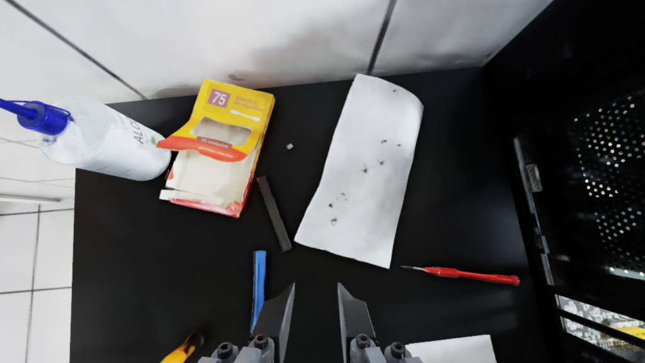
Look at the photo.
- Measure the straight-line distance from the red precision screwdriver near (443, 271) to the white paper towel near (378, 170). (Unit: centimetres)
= 13
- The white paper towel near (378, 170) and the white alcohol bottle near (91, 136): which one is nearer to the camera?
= white alcohol bottle
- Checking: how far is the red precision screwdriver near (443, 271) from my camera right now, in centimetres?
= 27
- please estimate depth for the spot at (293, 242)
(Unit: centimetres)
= 29
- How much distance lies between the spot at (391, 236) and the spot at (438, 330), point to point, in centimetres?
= 11
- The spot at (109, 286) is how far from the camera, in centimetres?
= 28
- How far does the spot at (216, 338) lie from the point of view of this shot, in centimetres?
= 27
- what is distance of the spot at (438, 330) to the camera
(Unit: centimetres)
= 27
